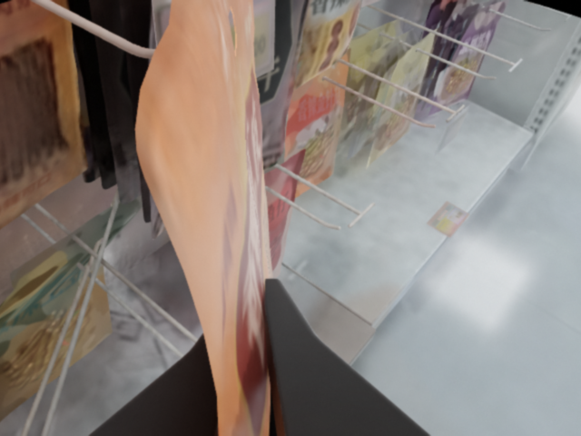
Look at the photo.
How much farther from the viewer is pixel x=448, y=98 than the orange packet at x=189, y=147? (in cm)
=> That's about 114.8 cm.
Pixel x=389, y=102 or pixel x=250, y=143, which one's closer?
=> It's pixel x=250, y=143.
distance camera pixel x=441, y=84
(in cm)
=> Pixel x=441, y=84 sits about 114.8 cm away.
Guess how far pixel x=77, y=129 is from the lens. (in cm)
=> About 47.3 cm.
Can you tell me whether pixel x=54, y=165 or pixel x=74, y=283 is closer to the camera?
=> Pixel x=54, y=165, I think.
